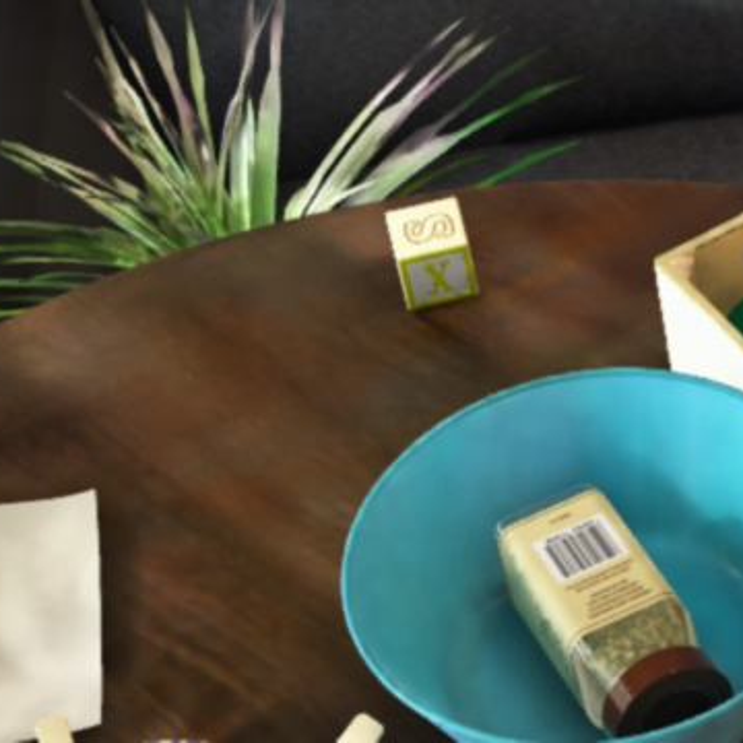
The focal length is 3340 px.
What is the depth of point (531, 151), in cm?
241.8
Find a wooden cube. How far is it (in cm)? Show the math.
Position in the image: (434, 256)
Edges: (420, 204), (443, 301)
Apparent size = √((443 − 420)² + (301 − 204)²) = 100 px
Actual size ≈ 4.0 cm
Depth = focal length × actual size ÷ apparent size = 3340 × 4.0 ÷ 100 = 133.6 cm
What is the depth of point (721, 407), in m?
1.202
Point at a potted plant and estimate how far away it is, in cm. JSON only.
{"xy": [201, 207], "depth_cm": 202.2}
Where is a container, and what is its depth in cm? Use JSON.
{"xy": [595, 632], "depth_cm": 114.7}
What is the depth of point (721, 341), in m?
1.235
